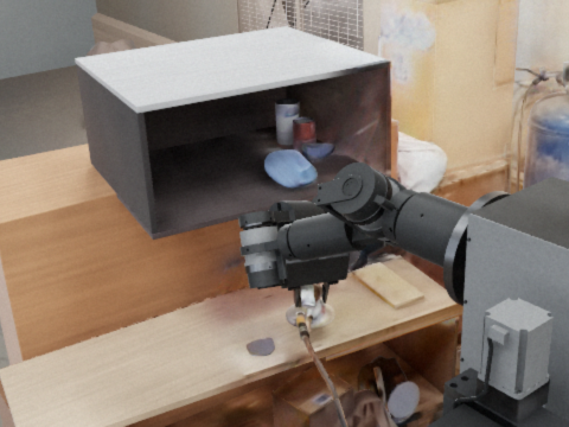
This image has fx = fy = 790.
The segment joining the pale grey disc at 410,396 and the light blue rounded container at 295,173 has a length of 0.76m.
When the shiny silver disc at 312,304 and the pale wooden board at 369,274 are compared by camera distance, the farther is the pale wooden board.
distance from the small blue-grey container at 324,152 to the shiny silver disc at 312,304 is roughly 0.46m
